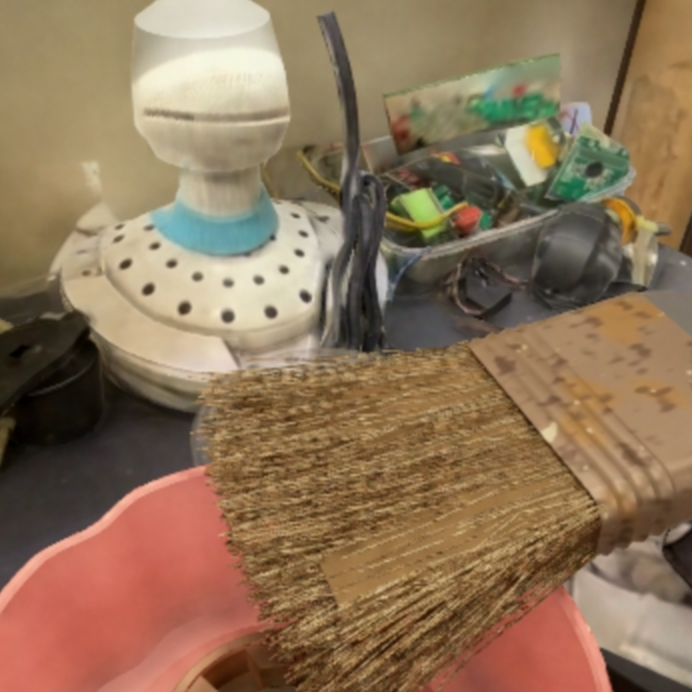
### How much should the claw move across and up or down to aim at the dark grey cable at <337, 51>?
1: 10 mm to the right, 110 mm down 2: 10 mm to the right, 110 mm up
2

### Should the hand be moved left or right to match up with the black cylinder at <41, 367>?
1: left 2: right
1

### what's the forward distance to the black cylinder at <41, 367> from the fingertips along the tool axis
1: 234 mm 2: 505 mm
1

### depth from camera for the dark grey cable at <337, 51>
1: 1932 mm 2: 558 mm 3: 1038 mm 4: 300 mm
4

